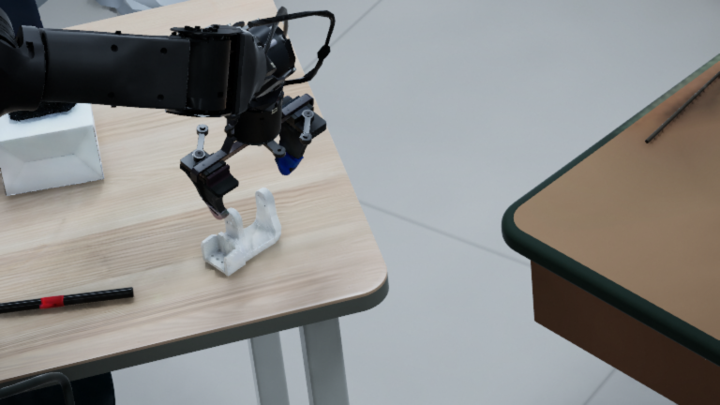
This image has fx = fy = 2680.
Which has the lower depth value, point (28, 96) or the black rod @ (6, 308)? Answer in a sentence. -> Point (28, 96) is nearer the lens.
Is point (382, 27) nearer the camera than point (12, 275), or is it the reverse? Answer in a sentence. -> Point (12, 275) is in front.
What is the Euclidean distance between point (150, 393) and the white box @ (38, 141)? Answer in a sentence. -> That's roughly 89 cm.
